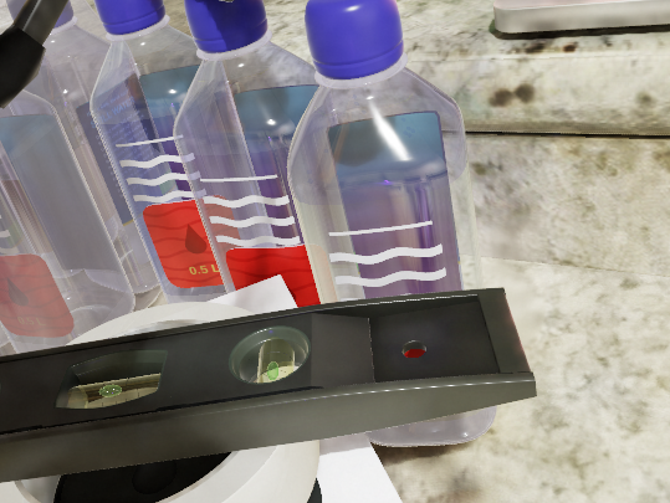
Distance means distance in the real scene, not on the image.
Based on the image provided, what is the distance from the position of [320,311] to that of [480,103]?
16.8 cm

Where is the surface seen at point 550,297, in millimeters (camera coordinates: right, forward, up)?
(103, 383, -22)

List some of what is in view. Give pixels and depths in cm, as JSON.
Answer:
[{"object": "black bar", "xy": [338, 393], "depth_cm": 19.7}]

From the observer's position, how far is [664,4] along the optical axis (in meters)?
0.309

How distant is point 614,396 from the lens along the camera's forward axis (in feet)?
1.070

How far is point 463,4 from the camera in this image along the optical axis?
395 mm

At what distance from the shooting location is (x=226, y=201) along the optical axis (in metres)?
0.315

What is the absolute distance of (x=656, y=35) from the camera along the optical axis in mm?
318

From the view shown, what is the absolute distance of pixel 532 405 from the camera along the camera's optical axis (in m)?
0.330

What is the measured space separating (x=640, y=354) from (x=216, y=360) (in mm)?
207

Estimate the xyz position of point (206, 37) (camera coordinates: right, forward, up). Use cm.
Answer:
(-4.9, 29.0, 8.2)

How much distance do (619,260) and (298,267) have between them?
16.2 centimetres

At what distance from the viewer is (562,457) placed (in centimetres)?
30.7

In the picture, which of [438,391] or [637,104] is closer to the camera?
[438,391]

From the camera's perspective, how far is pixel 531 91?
34.0cm

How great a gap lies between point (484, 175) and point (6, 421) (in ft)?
0.840

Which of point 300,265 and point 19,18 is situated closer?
point 19,18
